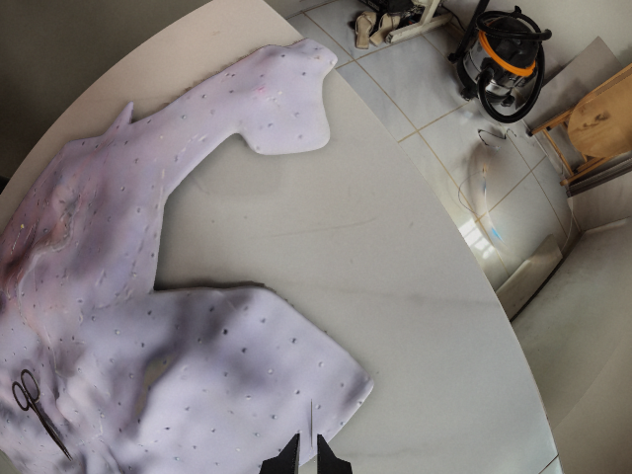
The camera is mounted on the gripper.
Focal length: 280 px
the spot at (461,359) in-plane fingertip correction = 4.0 inches to the right; 0.9 inches up.
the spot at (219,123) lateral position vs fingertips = 2.3 inches to the left.
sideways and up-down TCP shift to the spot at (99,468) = 6.7 inches to the left; 3.3 inches down.
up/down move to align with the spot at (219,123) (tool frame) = 7.0 inches up.
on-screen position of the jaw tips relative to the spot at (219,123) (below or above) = Below.
